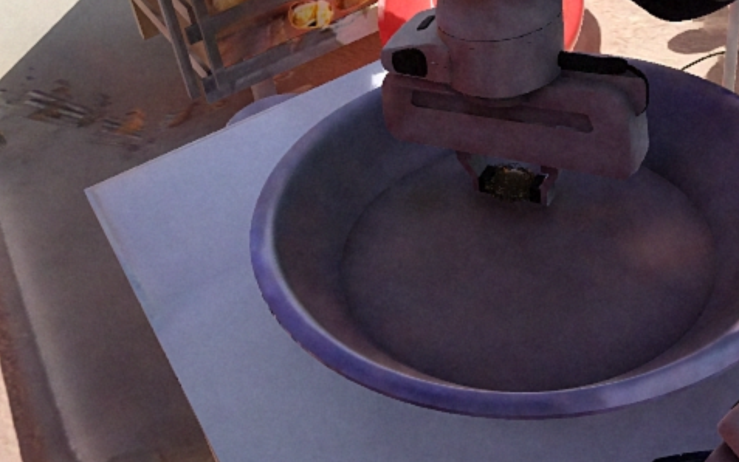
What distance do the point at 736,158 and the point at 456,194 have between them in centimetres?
21.3

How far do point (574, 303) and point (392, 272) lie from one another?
0.138 meters

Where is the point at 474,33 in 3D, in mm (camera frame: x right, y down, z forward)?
(72, -135, 639)

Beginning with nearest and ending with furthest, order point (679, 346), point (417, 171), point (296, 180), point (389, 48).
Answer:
point (679, 346), point (389, 48), point (296, 180), point (417, 171)

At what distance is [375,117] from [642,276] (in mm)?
265

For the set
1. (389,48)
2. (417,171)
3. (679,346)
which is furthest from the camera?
(417,171)

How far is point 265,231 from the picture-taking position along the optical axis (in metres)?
0.713

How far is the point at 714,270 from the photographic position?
2.285ft

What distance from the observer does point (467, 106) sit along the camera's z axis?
721 millimetres

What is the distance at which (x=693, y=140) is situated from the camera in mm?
764

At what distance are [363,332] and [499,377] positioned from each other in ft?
0.345

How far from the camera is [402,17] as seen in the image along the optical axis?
1834 millimetres

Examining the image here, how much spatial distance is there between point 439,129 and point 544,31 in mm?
132

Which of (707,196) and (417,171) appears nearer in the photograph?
(707,196)

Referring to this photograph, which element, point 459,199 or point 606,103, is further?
point 459,199

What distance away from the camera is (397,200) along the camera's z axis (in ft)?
2.653

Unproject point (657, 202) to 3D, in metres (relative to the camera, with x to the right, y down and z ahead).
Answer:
(0.224, -0.024, 0.759)

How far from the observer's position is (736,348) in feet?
1.870

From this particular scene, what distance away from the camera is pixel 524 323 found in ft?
2.244

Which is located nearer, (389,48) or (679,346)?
(679,346)

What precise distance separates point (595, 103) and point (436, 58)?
0.374 ft

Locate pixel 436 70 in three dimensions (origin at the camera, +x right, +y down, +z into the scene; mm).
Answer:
(49, -118, 685)

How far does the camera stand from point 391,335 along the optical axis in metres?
0.693
